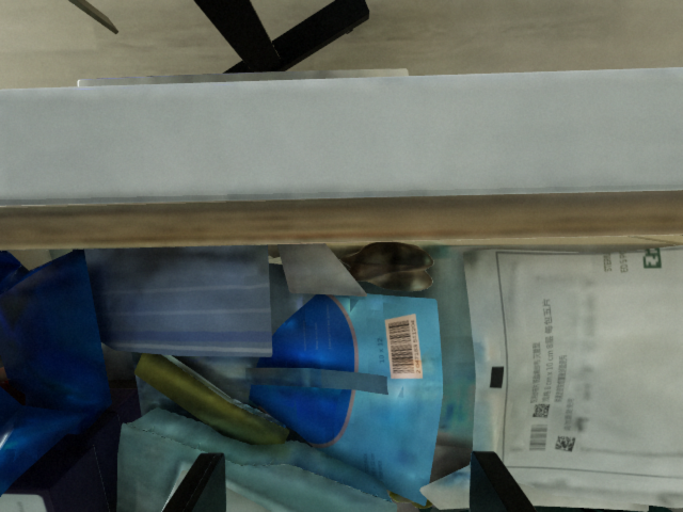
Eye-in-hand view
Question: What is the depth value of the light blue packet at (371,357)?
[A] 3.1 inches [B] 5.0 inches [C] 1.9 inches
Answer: B

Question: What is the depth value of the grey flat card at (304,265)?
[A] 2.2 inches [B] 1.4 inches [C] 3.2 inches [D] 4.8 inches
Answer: D

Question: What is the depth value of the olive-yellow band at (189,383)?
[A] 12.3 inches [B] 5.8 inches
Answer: B

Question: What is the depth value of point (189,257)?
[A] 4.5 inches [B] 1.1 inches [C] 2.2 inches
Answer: A

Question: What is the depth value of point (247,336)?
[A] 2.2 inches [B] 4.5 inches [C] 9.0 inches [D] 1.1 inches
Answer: B

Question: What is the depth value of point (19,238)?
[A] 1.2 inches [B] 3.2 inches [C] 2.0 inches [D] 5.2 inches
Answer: B

